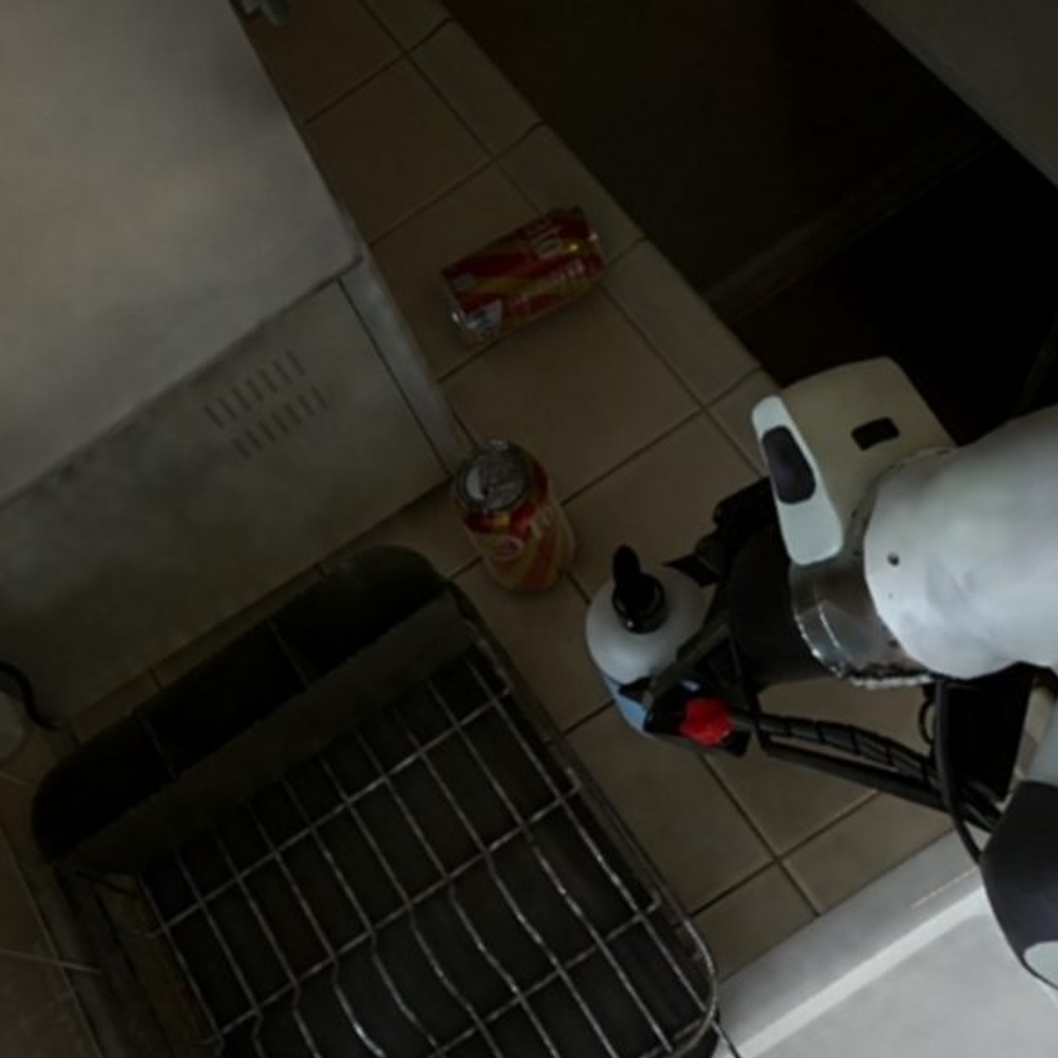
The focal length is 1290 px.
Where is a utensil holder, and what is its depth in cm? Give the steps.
Location: (132, 776)
Edge pixels: (41, 857), (442, 580)
Size in the image = sqrt((442 - 41)^2 + (857 - 580)^2) = 487 px
Actual size ≈ 30.9 cm
Distance = focal length * actual size / size in the image = 1290 * 30.9 / 487 = 81.9 cm
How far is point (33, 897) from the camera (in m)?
0.791
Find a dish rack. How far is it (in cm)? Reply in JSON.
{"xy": [297, 963], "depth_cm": 86.8}
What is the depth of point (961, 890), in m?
0.807
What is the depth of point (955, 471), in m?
0.441
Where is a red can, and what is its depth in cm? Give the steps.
Location: (500, 509)
Edge pixels: (470, 537), (554, 494)
Size in the image = sqrt((554 - 470)^2 + (537 - 494)^2) = 94 px
Actual size ≈ 6.3 cm
Distance = focal length * actual size / size in the image = 1290 * 6.3 / 94 = 86.5 cm
